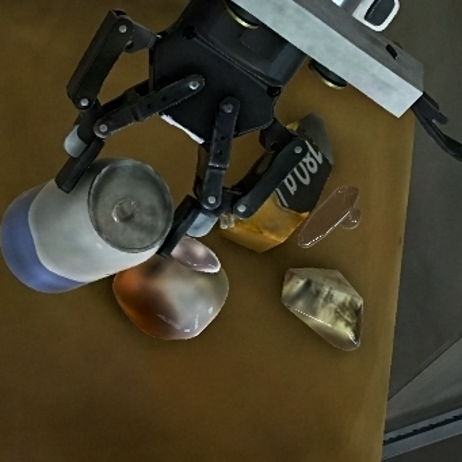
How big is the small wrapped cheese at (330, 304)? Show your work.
True span: about 6.3 cm
Edge pixels: (288, 269), (361, 330)
Apparent span = sqrt((361 - 288)^2 + (330 - 269)^2) = 95 px
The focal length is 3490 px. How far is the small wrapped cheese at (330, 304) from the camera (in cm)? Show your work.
Distance from the camera = focal length * true span / apparent span = 3490 * 6.3 / 95 = 231.4 cm
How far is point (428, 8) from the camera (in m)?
3.08
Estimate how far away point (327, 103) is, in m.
2.31
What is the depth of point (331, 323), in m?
2.23
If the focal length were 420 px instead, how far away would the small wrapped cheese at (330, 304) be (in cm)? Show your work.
Distance from the camera = focal length * true span / apparent span = 420 * 6.3 / 95 = 27.9 cm
